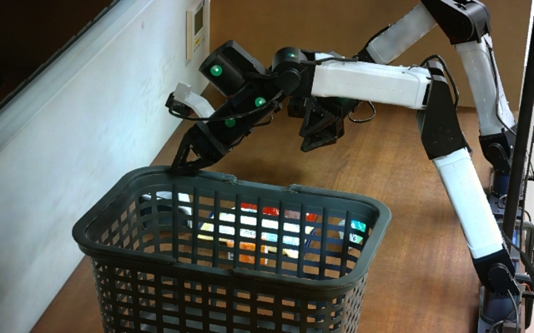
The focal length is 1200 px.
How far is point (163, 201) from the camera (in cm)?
196.3
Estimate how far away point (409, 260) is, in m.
2.267
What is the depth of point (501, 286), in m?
1.956
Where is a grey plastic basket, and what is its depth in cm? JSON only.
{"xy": [277, 285], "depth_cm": 163.5}
